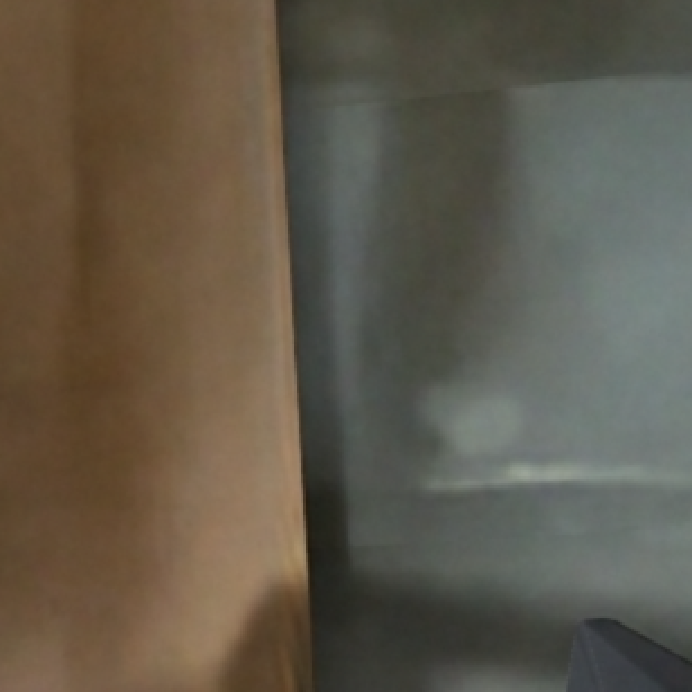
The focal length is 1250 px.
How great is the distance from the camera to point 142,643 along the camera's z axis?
0.156m

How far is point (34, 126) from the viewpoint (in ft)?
0.502

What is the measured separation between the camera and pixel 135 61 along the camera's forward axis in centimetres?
15.4

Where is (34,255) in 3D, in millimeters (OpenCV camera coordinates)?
(-39, -11, 153)

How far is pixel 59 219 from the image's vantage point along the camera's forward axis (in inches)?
6.04

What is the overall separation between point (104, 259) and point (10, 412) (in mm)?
23

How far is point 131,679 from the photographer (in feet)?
0.511

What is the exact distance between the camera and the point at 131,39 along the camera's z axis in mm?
154

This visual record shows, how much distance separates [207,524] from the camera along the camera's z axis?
0.511 feet

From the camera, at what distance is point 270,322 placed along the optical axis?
156mm

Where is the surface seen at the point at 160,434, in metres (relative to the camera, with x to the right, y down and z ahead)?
(-0.023, 0.011, 0.155)

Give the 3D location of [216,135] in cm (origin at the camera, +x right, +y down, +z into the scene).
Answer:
(-1.6, -2.6, 15.5)

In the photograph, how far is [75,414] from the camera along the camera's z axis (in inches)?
6.08
